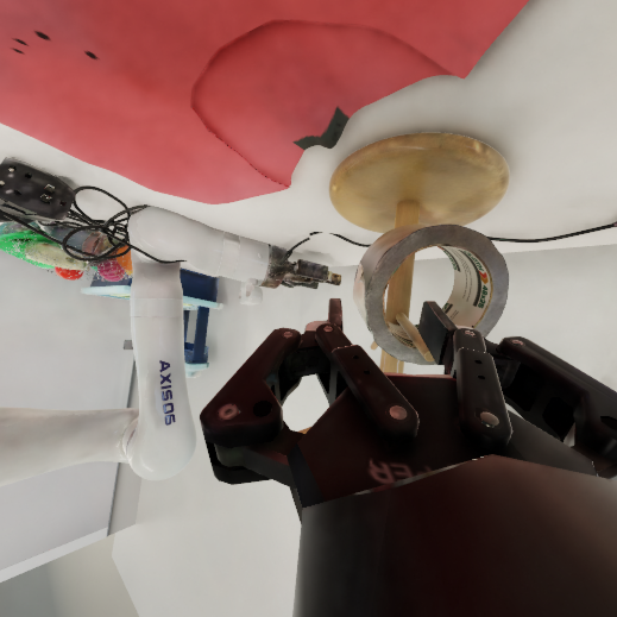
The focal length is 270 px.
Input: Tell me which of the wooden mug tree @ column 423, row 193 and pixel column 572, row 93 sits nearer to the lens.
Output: Pixel column 572, row 93
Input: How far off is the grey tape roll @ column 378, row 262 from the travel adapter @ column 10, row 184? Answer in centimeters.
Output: 40.9 cm
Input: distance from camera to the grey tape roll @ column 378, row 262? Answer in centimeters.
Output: 17.8 cm
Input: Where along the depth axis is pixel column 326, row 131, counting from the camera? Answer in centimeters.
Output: 18.9 cm
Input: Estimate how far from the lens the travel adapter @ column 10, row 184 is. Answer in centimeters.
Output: 32.0 cm
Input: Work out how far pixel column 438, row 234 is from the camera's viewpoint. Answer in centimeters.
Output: 17.3 cm
